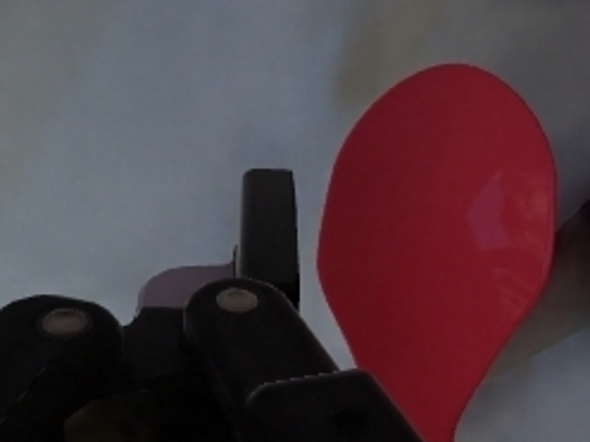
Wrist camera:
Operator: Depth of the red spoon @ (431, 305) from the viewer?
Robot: Around 19.0 cm.
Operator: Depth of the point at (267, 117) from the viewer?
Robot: Around 18.2 cm.
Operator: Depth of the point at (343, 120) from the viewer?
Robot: Around 18.3 cm.
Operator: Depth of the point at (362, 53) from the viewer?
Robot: Around 17.8 cm.
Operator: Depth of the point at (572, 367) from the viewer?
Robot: Around 20.4 cm.
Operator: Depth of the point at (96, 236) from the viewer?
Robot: Around 19.0 cm.
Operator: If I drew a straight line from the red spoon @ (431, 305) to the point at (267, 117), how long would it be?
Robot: Estimated: 3.9 cm.
